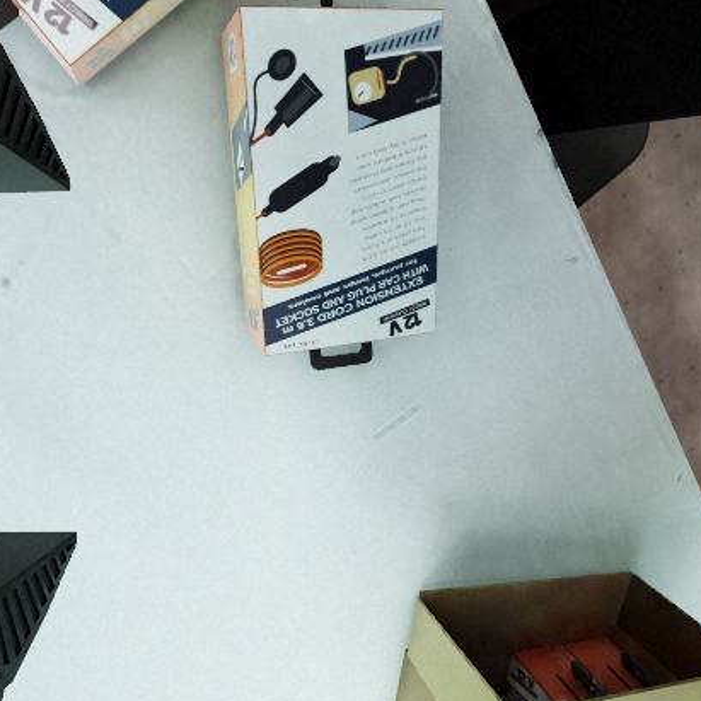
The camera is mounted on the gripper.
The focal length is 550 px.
How far should the jaws open to grab the product box @ (338, 139) (centimetres)? Roughly is fine. Answer: 11
Find the depth of the product box @ (338, 139). Answer in centimetres. Roughly is fine. Answer: 27
how long is the thing, the product box @ (338, 139)
Answer in centimetres. Roughly is fine. Answer: 18
